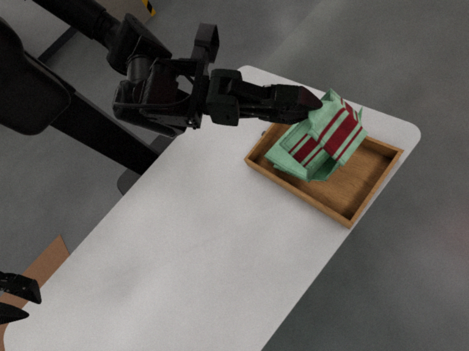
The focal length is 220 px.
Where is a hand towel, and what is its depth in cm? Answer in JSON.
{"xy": [330, 140], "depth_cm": 34.1}
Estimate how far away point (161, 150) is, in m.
1.43
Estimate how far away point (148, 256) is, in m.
0.61
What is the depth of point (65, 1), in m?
0.48
